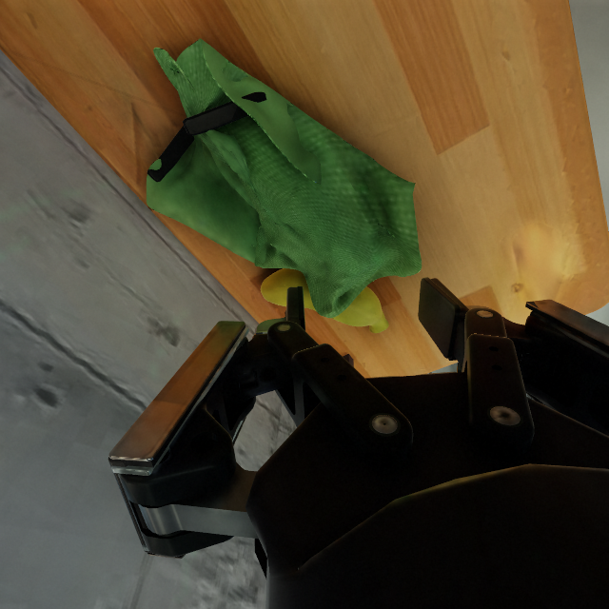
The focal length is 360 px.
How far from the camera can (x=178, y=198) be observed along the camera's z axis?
0.711 ft

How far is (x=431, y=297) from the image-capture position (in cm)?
15.5

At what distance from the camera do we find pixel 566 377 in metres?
0.12

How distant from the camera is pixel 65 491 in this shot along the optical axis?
5.17 inches

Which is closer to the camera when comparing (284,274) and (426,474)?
(426,474)

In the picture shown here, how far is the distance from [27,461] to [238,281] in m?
0.17

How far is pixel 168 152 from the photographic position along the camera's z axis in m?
0.21

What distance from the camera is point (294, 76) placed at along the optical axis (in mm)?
191

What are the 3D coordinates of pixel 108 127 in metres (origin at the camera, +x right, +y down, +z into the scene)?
(-0.113, -0.102, 0.208)

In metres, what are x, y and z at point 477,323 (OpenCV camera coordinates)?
(0.058, 0.006, 0.120)

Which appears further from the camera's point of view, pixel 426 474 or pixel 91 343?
pixel 91 343

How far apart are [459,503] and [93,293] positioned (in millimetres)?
183

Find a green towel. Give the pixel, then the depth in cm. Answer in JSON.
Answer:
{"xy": [260, 173], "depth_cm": 19.4}

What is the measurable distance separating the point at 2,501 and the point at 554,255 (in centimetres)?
31.7

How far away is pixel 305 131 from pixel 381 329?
15.1cm

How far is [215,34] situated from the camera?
0.593 feet

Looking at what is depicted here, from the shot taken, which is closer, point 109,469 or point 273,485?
point 273,485

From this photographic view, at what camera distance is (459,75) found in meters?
0.19
